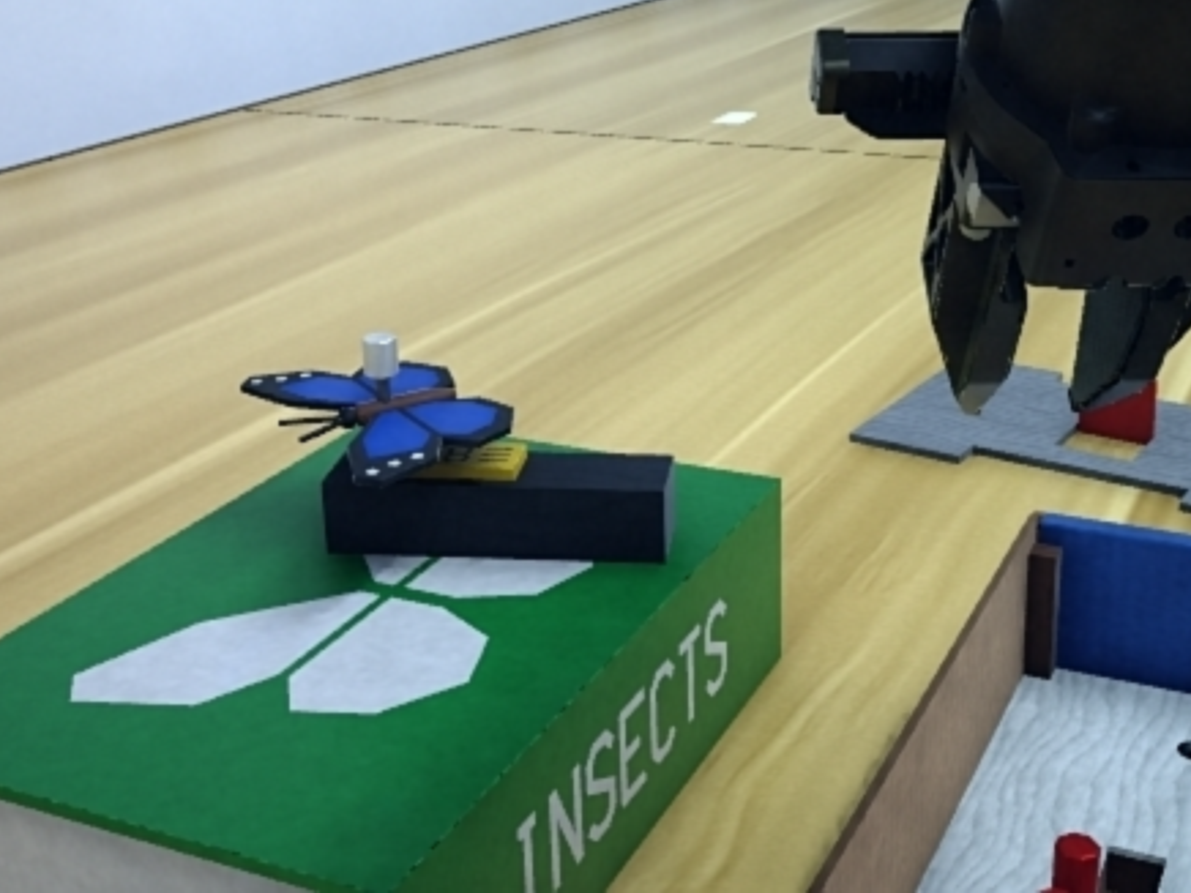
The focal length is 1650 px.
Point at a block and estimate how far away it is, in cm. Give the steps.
Pixel: (534, 514)
Endpoints: (322, 501), (674, 509)
Size in the image = sqrt((674 - 322)^2 + (509 - 501)^2) = 352 px
True size: about 9.8 cm
Distance = focal length * true size / size in the image = 1650 * 9.8 / 352 = 45.9 cm
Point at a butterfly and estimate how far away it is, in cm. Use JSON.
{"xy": [432, 410], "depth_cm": 45.8}
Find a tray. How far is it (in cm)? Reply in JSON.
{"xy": [1121, 596], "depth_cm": 47.4}
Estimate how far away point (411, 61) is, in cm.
177.3
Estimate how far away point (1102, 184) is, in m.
0.255
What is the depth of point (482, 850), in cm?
35.1
